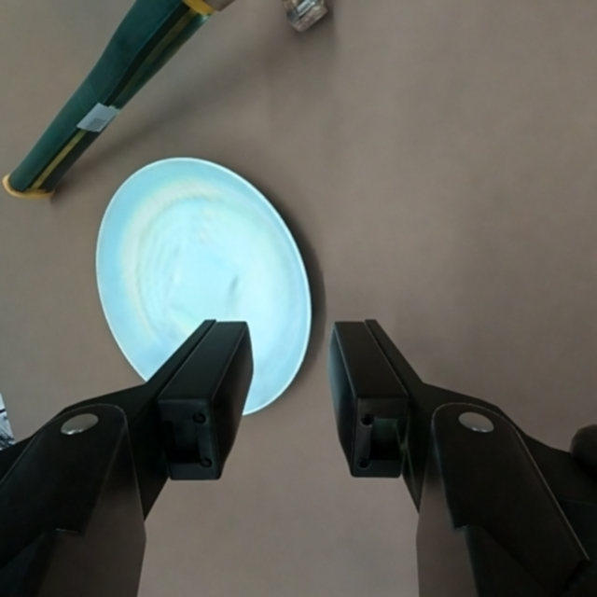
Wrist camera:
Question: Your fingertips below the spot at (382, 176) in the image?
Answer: yes

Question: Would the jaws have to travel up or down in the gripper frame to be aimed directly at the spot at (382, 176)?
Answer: up

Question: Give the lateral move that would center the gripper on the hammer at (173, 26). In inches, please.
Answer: left 2.2 inches

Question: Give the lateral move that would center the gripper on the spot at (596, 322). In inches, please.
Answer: right 5.8 inches

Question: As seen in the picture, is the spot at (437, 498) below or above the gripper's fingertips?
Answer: below

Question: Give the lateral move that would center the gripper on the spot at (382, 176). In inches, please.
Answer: right 1.9 inches

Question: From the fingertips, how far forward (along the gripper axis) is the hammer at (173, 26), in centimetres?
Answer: about 7.0 centimetres

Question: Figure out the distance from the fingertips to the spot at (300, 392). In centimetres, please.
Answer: about 12.9 centimetres

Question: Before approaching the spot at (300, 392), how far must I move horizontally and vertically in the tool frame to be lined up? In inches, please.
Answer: right 0.2 inches, then down 3.2 inches

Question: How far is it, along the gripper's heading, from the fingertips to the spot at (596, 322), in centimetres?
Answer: about 4.2 centimetres

